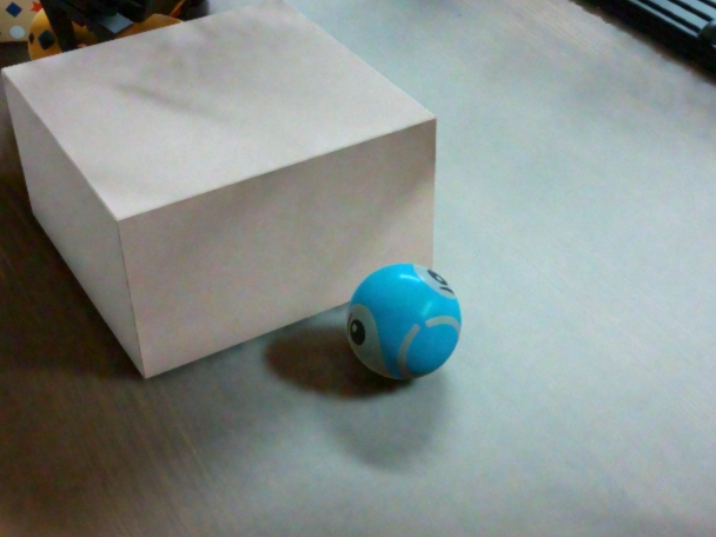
Let me check the distance from the blue ball at 404,317 to the white box at 205,242.
0.11 metres
Depth to the blue ball at 404,317, please.
0.58 metres
How far away does the white box at 205,242 sit from the point where this was shot?
0.60 metres
